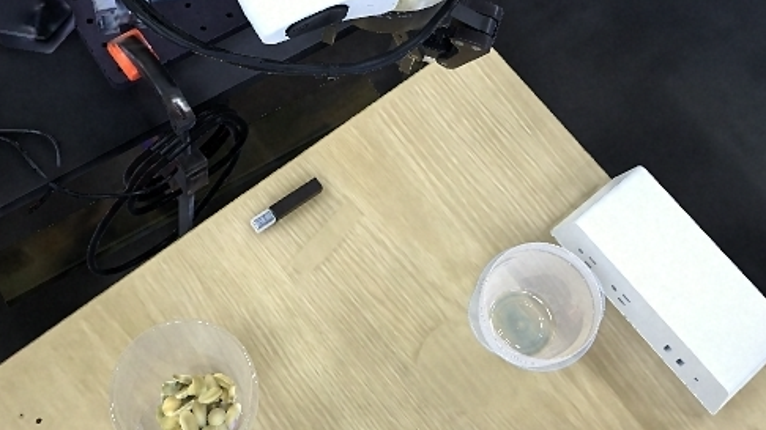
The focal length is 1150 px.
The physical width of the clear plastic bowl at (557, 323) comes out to 93 mm.
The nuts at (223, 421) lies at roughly 697 mm from the camera.
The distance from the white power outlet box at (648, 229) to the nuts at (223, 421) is 354 mm.
